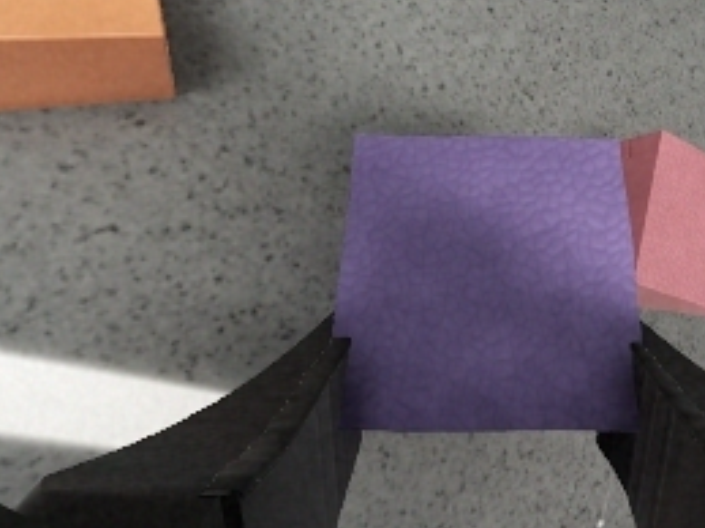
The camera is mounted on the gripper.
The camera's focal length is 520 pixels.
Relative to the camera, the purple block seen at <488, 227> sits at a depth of 10.7 cm.
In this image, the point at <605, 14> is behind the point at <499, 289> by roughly 13.5 cm.
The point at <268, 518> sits 7.0 cm from the camera.
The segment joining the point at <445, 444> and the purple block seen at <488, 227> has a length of 14.1 cm.
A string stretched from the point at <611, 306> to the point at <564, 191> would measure 2.6 cm.
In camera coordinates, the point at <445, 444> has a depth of 22.2 cm.
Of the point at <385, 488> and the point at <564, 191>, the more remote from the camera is the point at <385, 488>.
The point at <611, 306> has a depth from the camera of 9.7 cm.
